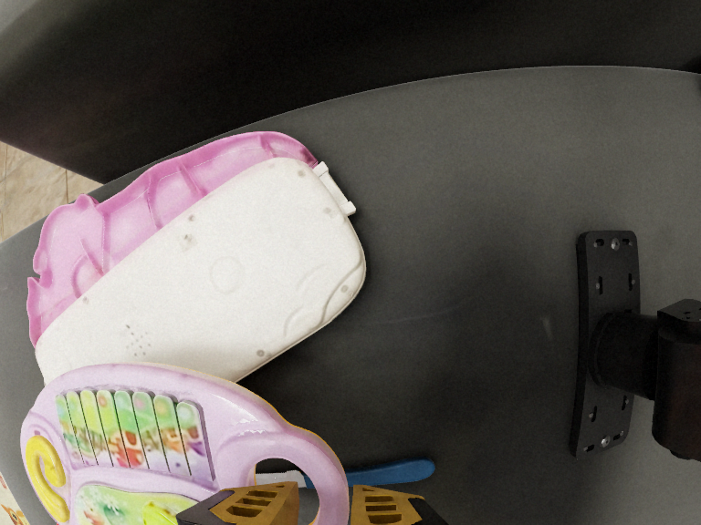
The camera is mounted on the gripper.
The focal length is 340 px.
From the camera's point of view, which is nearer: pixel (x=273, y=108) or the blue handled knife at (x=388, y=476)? the blue handled knife at (x=388, y=476)
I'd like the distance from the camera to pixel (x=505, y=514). about 222 millimeters
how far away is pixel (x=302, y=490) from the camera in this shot about 220 millimeters
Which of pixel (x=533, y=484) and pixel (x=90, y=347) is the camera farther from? pixel (x=533, y=484)
